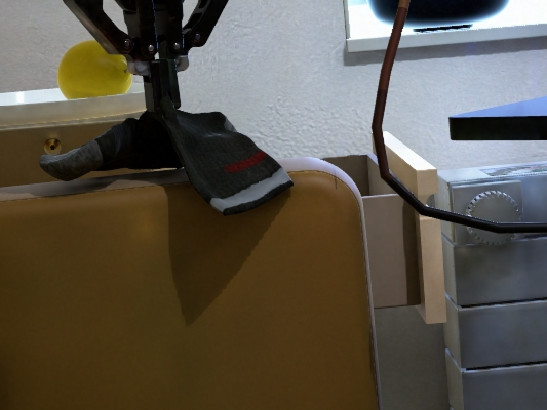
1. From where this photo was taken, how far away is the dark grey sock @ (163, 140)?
1.13 m
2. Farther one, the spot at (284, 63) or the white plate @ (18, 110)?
the spot at (284, 63)
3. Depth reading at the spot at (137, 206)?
1.08 m
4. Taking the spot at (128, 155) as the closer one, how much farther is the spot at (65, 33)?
0.60 m
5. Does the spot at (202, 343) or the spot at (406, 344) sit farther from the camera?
the spot at (406, 344)
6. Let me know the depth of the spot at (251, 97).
1.75 m
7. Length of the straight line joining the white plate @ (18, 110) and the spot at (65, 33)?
0.46 m
